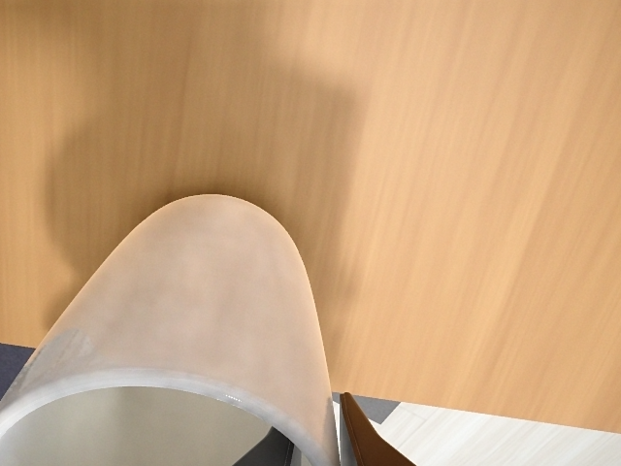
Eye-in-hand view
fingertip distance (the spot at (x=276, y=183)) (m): 0.087
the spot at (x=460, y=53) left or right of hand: right
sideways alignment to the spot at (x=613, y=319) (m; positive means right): +0.118
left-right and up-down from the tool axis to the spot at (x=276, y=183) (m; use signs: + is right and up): (-0.015, +0.060)
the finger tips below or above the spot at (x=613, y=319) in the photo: below
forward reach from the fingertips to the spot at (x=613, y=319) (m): 0.085
